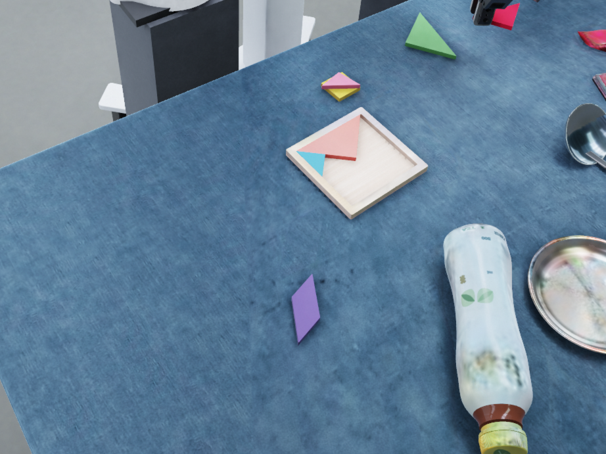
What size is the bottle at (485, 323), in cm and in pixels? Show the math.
Physical size: about 19.1 cm
Edge pixels: (470, 224), (500, 421)
Size in pixels = sqrt((500 - 470)^2 + (421 - 224)^2) = 199 px
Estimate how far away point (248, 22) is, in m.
1.47
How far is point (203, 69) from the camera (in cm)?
120.3
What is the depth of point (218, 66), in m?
1.22
